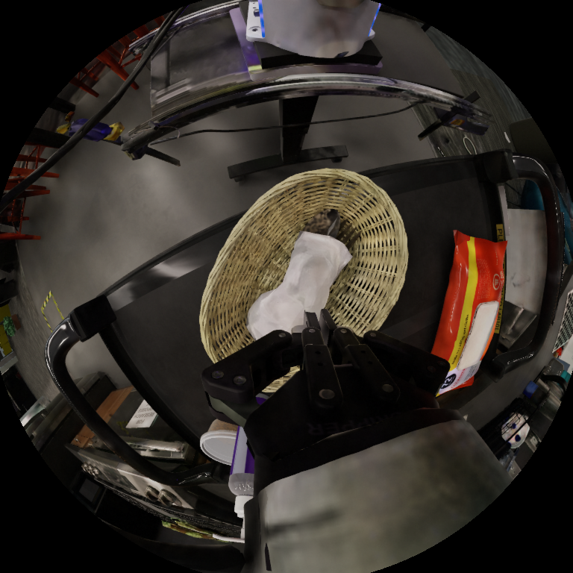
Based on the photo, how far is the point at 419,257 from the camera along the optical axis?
221 mm

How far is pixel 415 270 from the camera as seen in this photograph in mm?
226

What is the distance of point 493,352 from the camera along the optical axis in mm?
262

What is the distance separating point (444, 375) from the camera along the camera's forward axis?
0.077m

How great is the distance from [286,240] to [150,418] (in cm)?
90.9

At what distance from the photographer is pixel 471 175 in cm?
18.6

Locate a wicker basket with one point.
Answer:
(301, 179)

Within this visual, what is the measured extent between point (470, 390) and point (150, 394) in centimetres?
65.6

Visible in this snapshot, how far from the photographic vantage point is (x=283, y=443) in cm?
5.2

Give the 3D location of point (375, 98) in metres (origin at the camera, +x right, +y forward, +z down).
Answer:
(0.524, 0.763, -1.107)

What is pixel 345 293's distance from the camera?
22.1cm

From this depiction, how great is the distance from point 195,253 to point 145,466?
0.410 meters

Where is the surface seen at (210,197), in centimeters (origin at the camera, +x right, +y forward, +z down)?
(-38.8, 93.6, -45.6)

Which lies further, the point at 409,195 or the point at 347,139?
the point at 347,139

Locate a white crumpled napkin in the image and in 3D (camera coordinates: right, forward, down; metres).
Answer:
(297, 293), at (0.008, 0.161, 0.006)

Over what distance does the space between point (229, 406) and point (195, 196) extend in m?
1.099

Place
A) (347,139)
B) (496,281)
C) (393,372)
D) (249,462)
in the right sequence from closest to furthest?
1. (393,372)
2. (249,462)
3. (496,281)
4. (347,139)

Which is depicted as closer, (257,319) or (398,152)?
(257,319)

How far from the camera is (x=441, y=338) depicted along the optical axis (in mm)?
226
